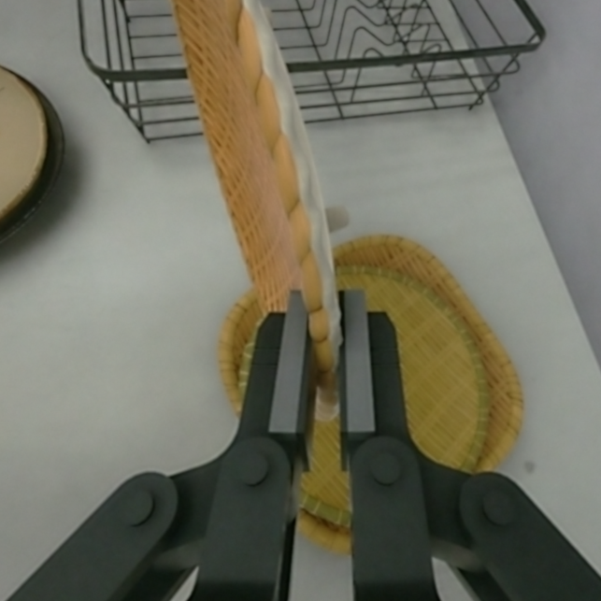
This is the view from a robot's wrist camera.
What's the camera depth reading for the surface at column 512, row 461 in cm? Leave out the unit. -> 34.1
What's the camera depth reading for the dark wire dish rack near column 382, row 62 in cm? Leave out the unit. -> 33.5
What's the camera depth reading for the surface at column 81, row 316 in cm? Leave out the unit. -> 36.0
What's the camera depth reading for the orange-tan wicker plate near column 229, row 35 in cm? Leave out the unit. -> 14.8
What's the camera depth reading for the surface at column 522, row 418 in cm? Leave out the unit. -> 31.2
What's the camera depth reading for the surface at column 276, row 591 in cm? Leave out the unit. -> 7.0
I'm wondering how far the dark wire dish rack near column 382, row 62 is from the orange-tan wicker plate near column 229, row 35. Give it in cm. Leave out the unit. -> 23.4
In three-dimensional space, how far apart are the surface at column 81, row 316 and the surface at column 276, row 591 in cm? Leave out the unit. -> 33.5
